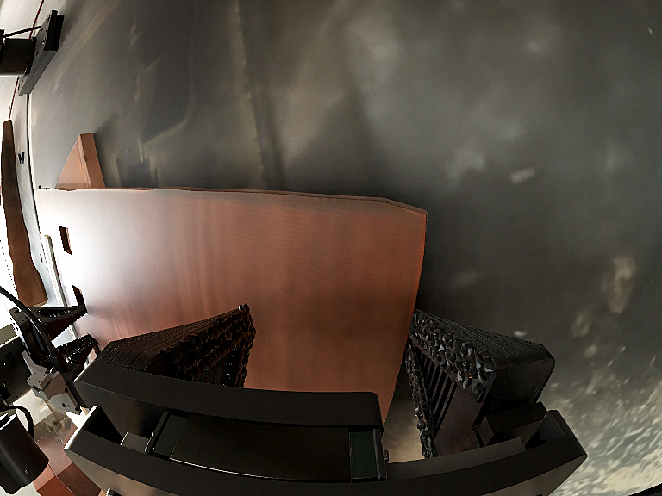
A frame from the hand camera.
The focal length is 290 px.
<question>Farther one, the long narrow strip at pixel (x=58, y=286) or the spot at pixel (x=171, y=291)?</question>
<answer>long narrow strip at pixel (x=58, y=286)</answer>
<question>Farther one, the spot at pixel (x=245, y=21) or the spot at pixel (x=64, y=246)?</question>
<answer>spot at pixel (x=64, y=246)</answer>
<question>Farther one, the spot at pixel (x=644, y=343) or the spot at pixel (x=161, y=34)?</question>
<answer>spot at pixel (x=161, y=34)</answer>
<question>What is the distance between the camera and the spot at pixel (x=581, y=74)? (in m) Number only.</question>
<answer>0.078</answer>
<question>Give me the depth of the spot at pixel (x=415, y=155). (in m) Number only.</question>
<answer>0.119</answer>
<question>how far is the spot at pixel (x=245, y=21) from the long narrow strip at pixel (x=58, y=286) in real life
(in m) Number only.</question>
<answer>0.384</answer>
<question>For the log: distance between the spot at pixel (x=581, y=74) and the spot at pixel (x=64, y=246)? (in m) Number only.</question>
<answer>0.455</answer>
